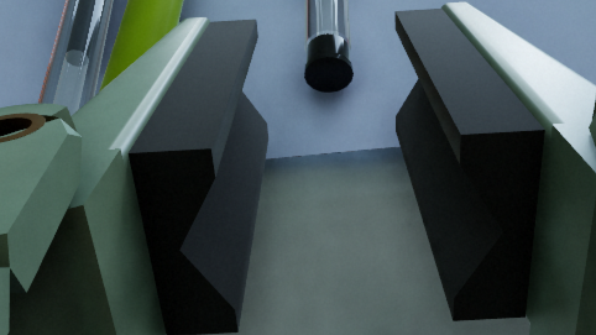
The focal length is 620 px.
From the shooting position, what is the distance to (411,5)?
5.53 inches

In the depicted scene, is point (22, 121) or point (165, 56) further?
point (165, 56)

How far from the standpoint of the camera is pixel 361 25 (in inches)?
5.42

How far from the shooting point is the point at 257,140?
0.324 ft

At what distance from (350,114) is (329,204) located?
0.80 inches

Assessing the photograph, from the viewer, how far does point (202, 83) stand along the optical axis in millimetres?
73

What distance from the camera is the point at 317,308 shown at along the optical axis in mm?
99

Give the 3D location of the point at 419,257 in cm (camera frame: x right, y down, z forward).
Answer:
(2.0, 1.5, 10.3)

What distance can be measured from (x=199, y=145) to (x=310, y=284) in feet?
0.167

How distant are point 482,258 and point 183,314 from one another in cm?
3.1

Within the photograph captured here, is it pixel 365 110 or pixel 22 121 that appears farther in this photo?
pixel 365 110

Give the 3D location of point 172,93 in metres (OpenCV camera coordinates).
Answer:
(-0.014, -0.008, 0.070)

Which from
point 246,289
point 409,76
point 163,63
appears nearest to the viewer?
point 163,63

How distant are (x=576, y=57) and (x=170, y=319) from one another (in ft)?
0.330

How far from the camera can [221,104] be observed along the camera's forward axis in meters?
0.066

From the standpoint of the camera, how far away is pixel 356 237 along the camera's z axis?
0.349 feet

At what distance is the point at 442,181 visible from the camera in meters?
0.078

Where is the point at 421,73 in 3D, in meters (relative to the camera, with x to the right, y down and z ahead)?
(0.015, -0.012, 0.076)

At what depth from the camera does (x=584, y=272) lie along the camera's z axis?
0.048 m

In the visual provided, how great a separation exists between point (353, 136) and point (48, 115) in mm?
74

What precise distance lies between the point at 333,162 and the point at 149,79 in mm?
52

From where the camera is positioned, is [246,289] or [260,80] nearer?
[246,289]

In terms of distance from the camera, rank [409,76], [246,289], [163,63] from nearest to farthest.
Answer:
[163,63] < [246,289] < [409,76]
